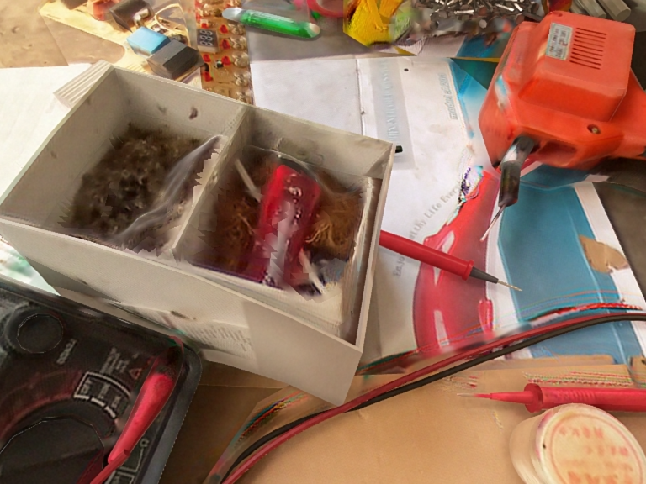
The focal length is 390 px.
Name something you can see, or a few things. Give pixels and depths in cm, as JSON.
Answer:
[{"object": "green lighter", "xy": [236, 14], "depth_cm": 40.3}, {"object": "red multimeter probe", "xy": [394, 242], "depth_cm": 26.1}, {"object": "orange soldering gun", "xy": [548, 93], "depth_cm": 25.6}, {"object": "white cardboard parts box", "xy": [291, 236], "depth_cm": 17.4}]

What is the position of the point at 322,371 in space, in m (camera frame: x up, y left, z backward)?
(-0.063, 0.001, -0.188)

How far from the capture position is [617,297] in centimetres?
25.0

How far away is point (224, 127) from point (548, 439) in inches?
8.19

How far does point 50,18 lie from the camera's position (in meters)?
0.42

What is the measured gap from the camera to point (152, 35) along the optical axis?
0.37 metres

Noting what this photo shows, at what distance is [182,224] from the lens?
15.5 cm

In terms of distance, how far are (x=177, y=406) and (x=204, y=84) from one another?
287 mm

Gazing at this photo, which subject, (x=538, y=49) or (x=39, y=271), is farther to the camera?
(x=538, y=49)

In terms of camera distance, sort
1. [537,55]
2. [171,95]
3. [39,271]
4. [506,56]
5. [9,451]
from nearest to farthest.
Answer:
1. [9,451]
2. [39,271]
3. [171,95]
4. [537,55]
5. [506,56]

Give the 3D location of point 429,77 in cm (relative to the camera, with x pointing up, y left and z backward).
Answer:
(14.9, -9.6, -35.6)

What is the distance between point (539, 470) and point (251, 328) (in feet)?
0.45

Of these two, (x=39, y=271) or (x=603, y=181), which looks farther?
(x=603, y=181)

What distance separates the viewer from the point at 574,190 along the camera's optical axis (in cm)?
29.2

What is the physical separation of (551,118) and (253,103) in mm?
229

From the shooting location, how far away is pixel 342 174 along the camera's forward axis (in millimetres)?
210

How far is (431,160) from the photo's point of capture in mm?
308

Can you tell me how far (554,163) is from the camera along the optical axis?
26.4 centimetres
